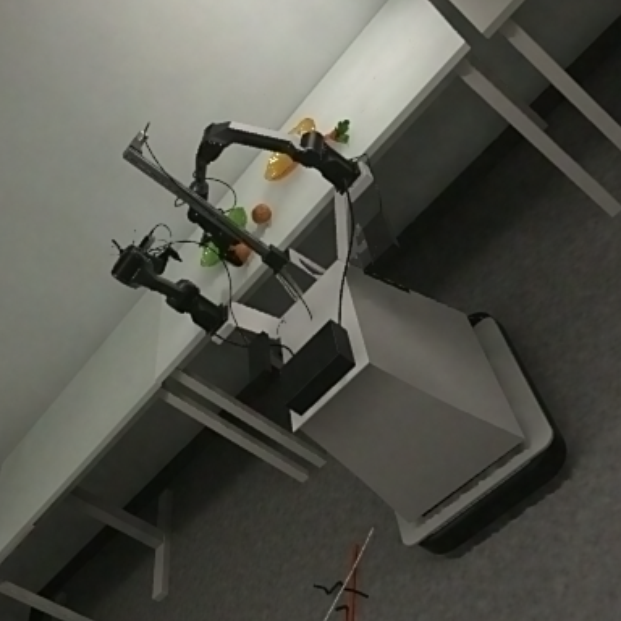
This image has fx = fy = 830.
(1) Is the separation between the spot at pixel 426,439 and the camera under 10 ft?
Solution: Yes.
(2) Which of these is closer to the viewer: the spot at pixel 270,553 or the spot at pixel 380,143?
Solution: The spot at pixel 380,143.
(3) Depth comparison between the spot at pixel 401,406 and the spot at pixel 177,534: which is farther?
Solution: The spot at pixel 177,534.
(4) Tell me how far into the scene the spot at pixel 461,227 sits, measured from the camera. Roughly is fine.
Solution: Approx. 11 ft.
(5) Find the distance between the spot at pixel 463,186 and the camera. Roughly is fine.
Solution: Approx. 11 ft.
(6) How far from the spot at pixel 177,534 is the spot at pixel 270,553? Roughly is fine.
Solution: Approx. 3 ft.
